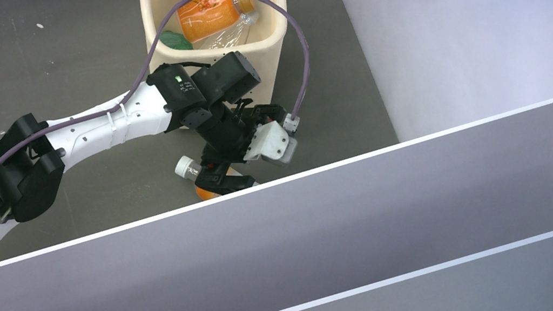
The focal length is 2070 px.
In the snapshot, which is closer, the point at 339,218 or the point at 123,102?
the point at 339,218

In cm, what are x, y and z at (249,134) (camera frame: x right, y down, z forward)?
(-3.8, -3.0, 296.7)

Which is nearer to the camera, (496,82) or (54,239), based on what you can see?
(496,82)

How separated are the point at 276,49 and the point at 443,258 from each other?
612 mm

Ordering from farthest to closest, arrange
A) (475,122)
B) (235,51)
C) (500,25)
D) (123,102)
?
(235,51)
(123,102)
(500,25)
(475,122)

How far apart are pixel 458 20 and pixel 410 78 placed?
1.079 feet

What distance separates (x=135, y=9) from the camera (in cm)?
331.4

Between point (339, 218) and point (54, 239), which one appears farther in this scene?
point (54, 239)

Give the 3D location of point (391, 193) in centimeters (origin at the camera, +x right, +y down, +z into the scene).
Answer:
(12.6, 4.1, 228.5)

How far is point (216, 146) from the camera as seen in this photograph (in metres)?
2.961

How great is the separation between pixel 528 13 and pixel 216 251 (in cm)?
49.8

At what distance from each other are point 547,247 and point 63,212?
3.754 feet

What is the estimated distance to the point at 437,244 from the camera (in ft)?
8.120

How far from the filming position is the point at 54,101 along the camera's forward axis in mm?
3235

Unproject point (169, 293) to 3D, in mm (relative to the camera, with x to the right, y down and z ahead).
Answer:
(-120, 155, 2323)

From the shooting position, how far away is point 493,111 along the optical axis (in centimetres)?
271.1

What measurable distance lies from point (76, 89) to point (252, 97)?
298 mm

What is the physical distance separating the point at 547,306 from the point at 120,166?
1007mm

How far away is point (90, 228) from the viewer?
10.311ft

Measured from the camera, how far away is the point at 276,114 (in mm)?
2986

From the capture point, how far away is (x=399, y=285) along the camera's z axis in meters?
2.140

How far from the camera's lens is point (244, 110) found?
9.982ft

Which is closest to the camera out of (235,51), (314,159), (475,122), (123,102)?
(475,122)
